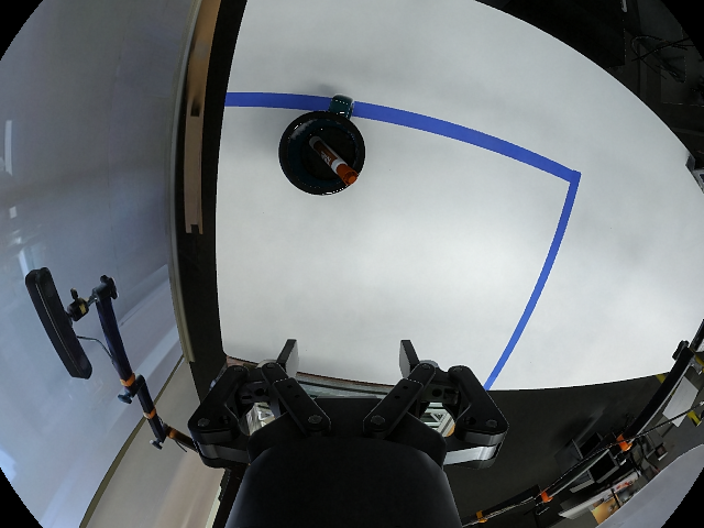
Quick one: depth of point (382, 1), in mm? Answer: Somewhere near 294 millimetres.
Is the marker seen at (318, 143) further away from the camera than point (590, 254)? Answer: no
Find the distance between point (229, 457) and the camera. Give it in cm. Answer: Looks like 9.5 centimetres.
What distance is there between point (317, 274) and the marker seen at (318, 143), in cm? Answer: I get 21.7 centimetres.
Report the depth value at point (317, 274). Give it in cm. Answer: Point (317, 274) sits about 47.2 centimetres away.
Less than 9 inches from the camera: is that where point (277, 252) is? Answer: no
